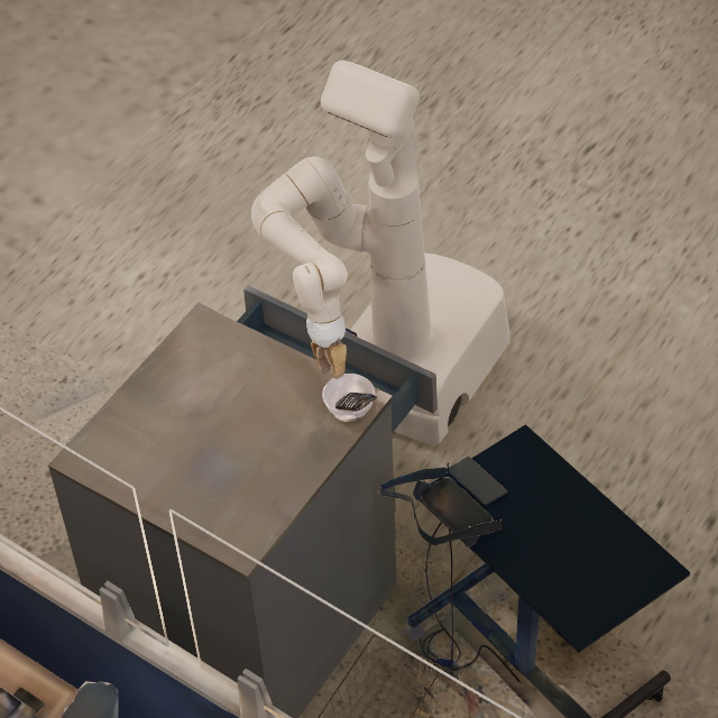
The point at column 610, row 544 appears at a camera distance of 446 cm.
Seen from the camera, the point at column 377, row 251 lies at a depth of 500 cm.
From the lens, the black wrapped snack bar located at column 359, row 403 is about 445 cm away.
